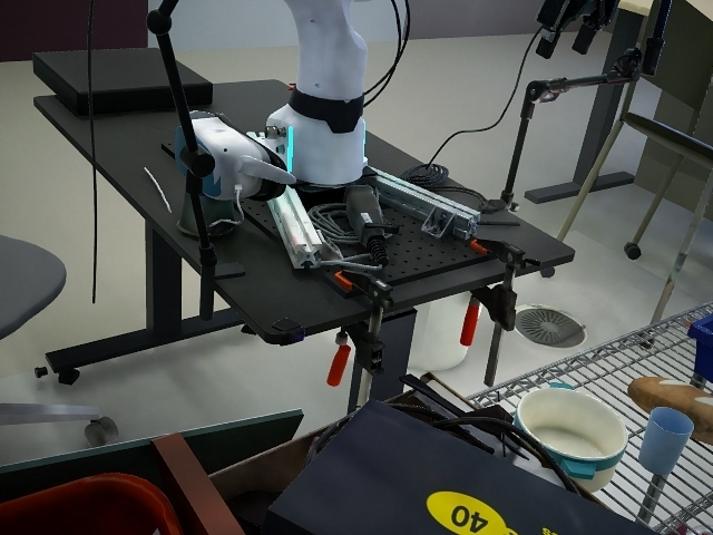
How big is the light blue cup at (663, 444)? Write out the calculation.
Actual span ≈ 7.8 cm
Endpoints: (654, 473), (675, 410)
Span in the image = √((675 − 654)² + (473 − 410)²) = 66 px
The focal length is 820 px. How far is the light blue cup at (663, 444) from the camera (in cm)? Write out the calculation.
Distance = focal length × actual span / span in the image = 820 × 7.8 / 66 = 96.9 cm
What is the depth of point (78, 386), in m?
2.070
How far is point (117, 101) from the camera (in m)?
1.679
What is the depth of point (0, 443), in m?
1.862
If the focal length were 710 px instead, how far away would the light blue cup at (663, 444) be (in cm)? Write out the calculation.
Distance = focal length × actual span / span in the image = 710 × 7.8 / 66 = 83.9 cm
